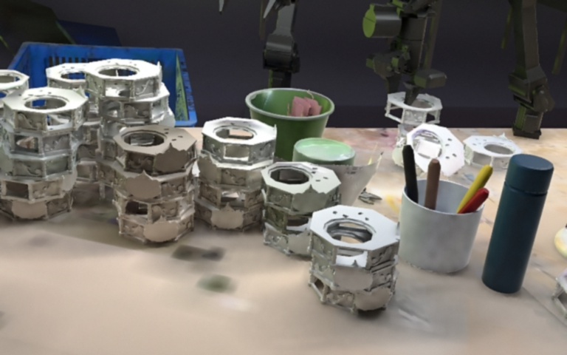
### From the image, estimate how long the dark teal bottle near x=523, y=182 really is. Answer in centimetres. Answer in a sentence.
It's about 20.5 cm long.

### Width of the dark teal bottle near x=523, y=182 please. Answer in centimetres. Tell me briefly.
About 5.8 cm.

